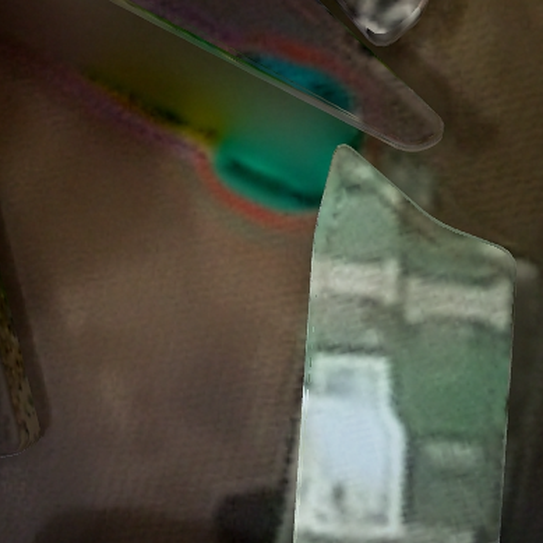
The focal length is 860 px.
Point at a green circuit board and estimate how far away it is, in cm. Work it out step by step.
Pixel: (411, 372)
Endpoints: (305, 350), (510, 363)
Size in the image = √((510 − 305)² + (363 − 350)²) = 205 px
Physical size ≈ 3.3 cm
Depth = focal length × physical size ÷ size in the image = 860 × 3.3 ÷ 205 = 13.8 cm
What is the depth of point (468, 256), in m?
0.14
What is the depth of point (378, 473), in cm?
14.2
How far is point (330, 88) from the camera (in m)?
0.14
